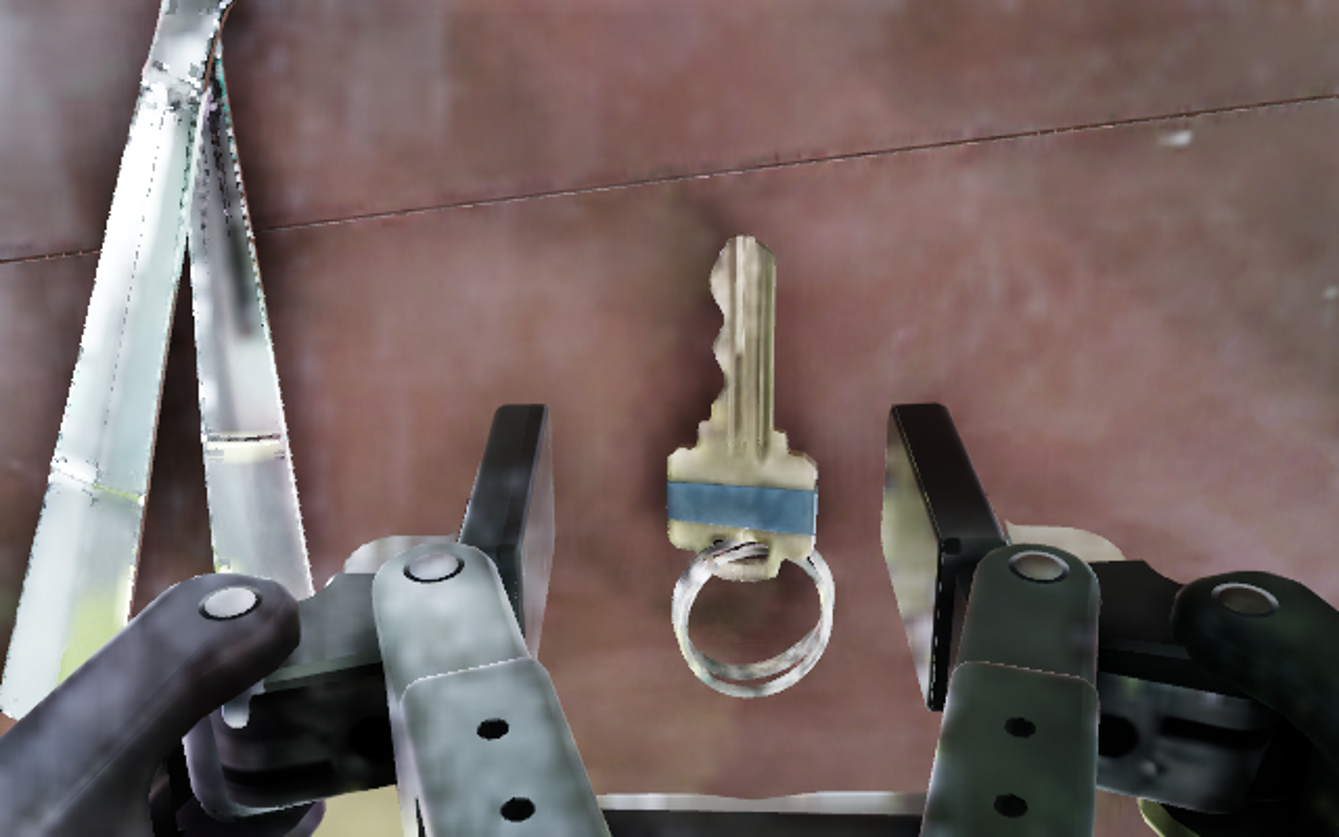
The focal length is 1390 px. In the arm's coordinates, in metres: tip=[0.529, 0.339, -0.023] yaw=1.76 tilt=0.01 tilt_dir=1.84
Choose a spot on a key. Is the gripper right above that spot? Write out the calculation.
Key: at (754, 484)
Going straight down, the gripper lands at: (717, 423)
Gap right in the picture ≈ 0.005 m
Gap up in the picture ≈ -0.009 m
Picture right, in the arm's axes = (cos(yaw), sin(yaw)) = (cos(1.76), sin(1.76)) = (-0.188, 0.982)
Picture up, in the arm's axes = (-sin(yaw), cos(yaw)) = (-0.982, -0.188)
Move = gap right × picture right + gap up × picture up = 0.005 × (-0.188, 0.982) + (-0.009) × (-0.982, -0.188) = (0.008, 0.007) m
Goal = tip + move = (0.529, 0.339) + (0.008, 0.007) = (0.537, 0.346) m
Distance to move = √(0.008² + 0.007²) = 0.011 m
Lined up (within 0.02 m)? 0.011 < 0.02, so yes
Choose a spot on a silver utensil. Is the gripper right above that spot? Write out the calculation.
Silver utensil: at (237, 356)
Going straight down, the gripper lands at: (717, 423)
Gap right in the picture ≈ -0.063 m
Gap up in the picture ≈ 0.012 m
Picture right, in the arm's axes = (cos(yaw), sin(yaw)) = (cos(1.76), sin(1.76)) = (-0.188, 0.982)
Picture up, in the arm's axes = (-sin(yaw), cos(yaw)) = (-0.982, -0.188)
Move = gap right × picture right + gap up × picture up = -0.063 × (-0.188, 0.982) + 0.012 × (-0.982, -0.188) = (0.000, -0.064) m
Goal = tip + move = (0.529, 0.339) + (0.000, -0.064) = (0.529, 0.275) m
Distance to move = √(0.000² + (-0.064)²) = 0.064 m
Lined up (within 0.02 m)? 0.064 ≥ 0.02, so no
